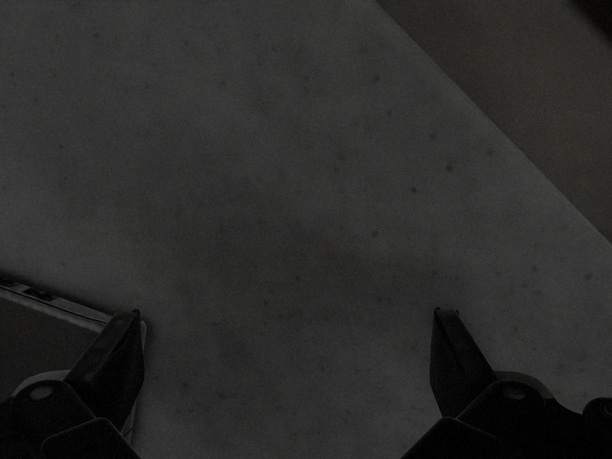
The distance between the lens and the spot at pixel (260, 357) is 226 millimeters.
From the lens, the spot at pixel (550, 365) is about 194 millimeters away.
In camera coordinates, the spot at pixel (326, 320) has a depth of 214 millimeters.
In this image, the spot at pixel (605, 147) is behind the spot at pixel (143, 171) by roughly 96 millimeters.
From where the picture was taken, the spot at pixel (198, 10) is about 202 millimeters away.
The spot at pixel (468, 416) appears at a camera distance of 109 millimeters.
The distance of the spot at pixel (260, 357) from the spot at pixel (326, 320) is about 33 millimeters.
